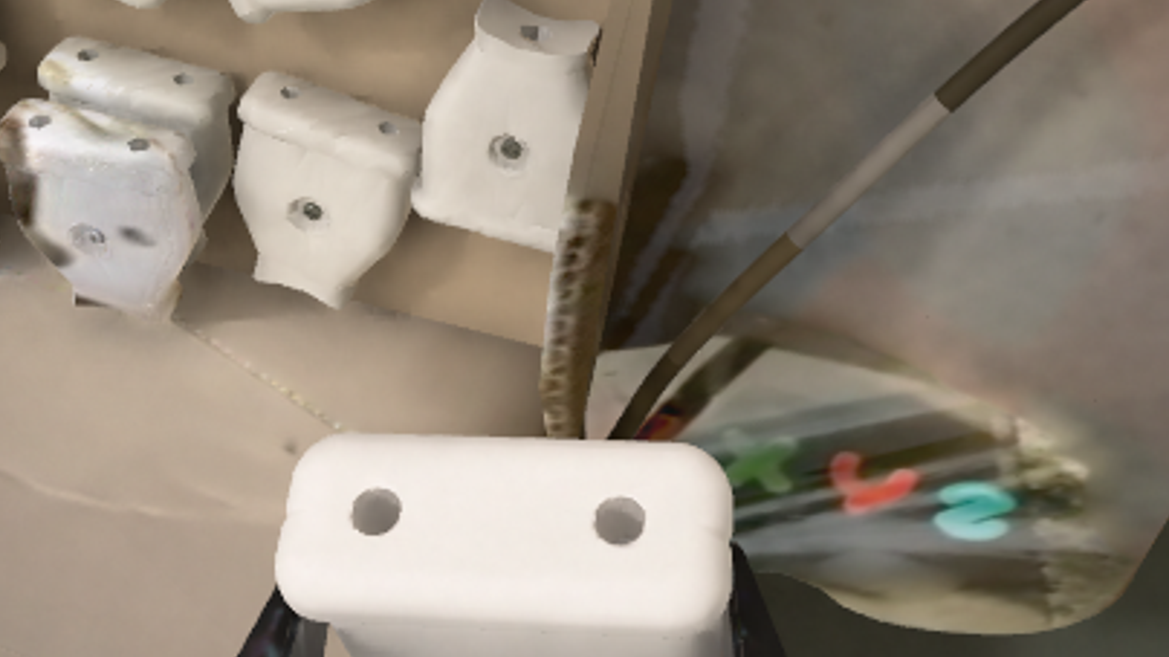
### Does the stained white plastic bracket located at (140,232) measure less than 1.7 cm from side to side? Reply YES or NO.
NO

### Which sits closer to the camera, the stained white plastic bracket located at (140,232) or the white plastic housing located at (449,522), in this frame?
That's the white plastic housing.

